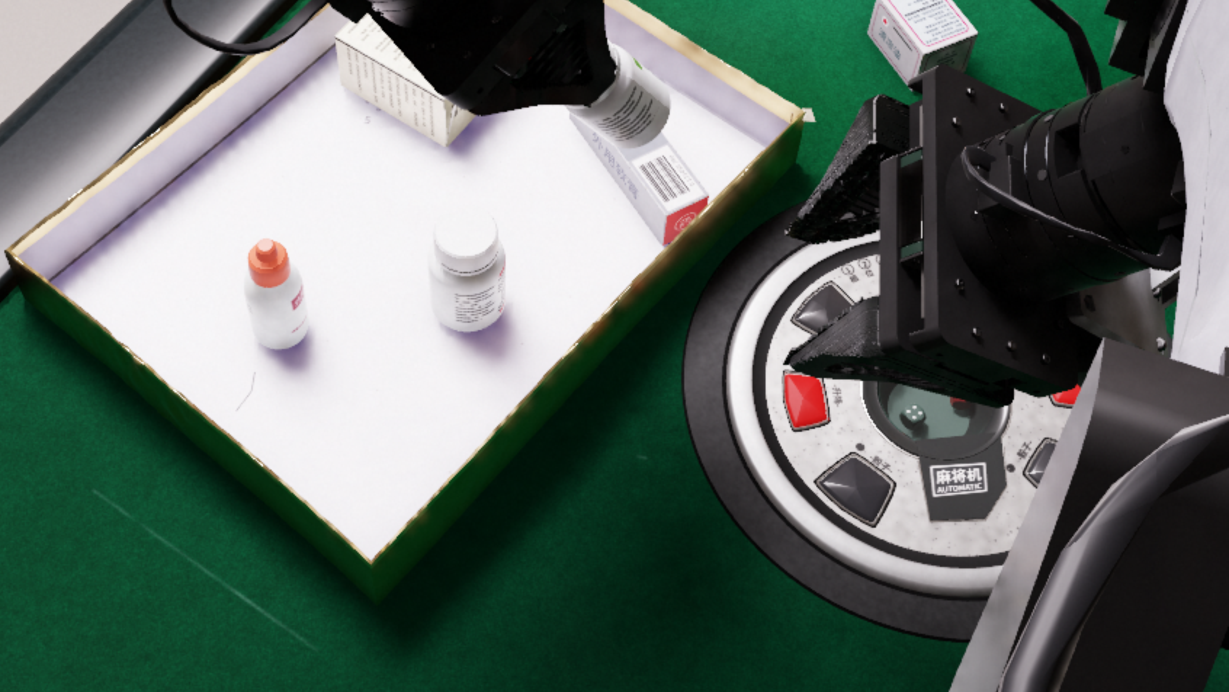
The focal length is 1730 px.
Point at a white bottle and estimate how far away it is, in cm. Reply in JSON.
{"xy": [270, 316], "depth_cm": 78.6}
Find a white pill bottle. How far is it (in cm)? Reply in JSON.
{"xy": [635, 119], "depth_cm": 69.7}
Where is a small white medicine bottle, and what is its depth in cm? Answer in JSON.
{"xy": [472, 303], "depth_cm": 79.3}
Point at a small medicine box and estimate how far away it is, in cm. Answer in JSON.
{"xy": [915, 26], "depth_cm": 88.7}
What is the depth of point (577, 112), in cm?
69.2
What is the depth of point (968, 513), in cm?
76.1
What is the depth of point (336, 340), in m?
0.814
